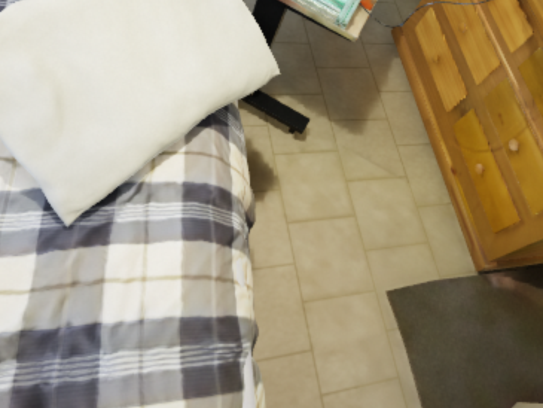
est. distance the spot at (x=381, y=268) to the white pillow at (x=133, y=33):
137.3 centimeters
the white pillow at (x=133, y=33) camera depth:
115.1 centimeters
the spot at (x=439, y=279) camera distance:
211.3 centimeters
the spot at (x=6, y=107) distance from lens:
102.0 centimeters
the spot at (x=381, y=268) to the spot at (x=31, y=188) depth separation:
93.5 centimeters
